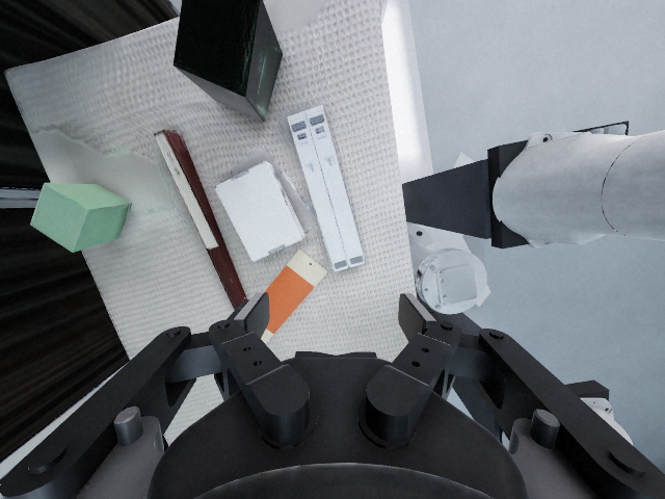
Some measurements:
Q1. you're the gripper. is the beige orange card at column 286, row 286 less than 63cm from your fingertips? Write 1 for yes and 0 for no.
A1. 1

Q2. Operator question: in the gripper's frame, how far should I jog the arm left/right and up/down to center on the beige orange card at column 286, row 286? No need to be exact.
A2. left: 9cm, down: 9cm

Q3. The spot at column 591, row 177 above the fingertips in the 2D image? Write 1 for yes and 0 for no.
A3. 1

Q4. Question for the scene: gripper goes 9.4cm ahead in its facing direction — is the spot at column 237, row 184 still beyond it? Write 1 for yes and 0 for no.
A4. 1

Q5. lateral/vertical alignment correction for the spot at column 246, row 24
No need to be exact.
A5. left: 10cm, up: 27cm

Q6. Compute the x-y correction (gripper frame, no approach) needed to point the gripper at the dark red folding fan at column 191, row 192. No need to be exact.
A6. left: 23cm, up: 8cm

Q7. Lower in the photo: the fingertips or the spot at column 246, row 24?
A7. the fingertips

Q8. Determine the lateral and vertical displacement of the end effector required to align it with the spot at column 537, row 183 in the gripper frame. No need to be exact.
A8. right: 28cm, up: 9cm

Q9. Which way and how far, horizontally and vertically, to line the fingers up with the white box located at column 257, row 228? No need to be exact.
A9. left: 12cm, up: 3cm

